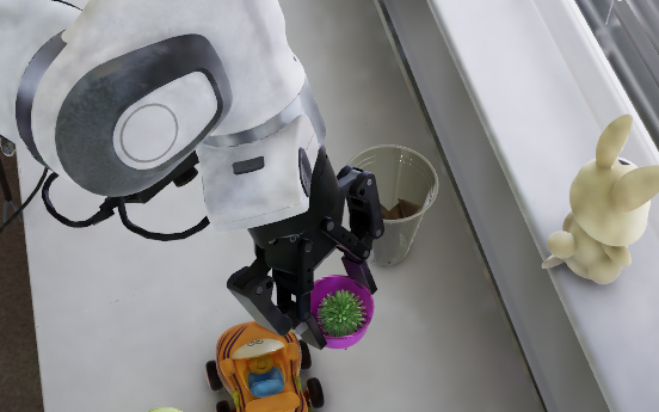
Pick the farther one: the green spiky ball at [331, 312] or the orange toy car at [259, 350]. orange toy car
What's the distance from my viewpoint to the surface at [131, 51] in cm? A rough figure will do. 61
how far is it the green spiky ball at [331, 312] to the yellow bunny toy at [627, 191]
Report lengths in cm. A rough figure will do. 27
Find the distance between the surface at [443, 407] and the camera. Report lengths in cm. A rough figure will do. 102
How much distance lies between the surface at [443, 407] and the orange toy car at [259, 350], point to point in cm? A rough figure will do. 19
